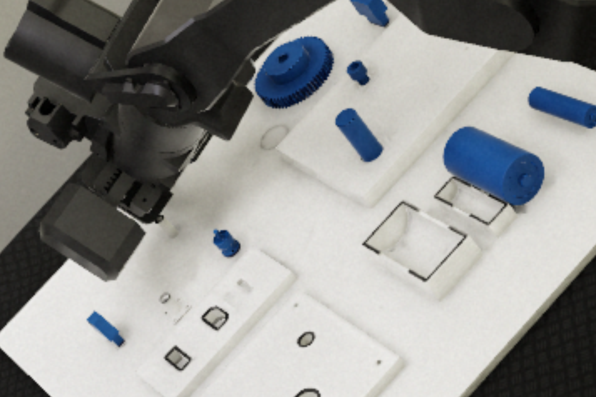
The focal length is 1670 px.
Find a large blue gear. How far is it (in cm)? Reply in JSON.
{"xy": [303, 59], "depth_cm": 120.5}
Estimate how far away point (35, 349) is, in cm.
119.9
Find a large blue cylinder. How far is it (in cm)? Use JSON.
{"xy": [521, 180], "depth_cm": 100.0}
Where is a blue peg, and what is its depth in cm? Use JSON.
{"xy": [369, 144], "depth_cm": 109.1}
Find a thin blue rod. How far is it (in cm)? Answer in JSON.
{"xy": [545, 97], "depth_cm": 104.2}
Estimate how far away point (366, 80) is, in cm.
115.3
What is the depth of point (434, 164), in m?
1.08
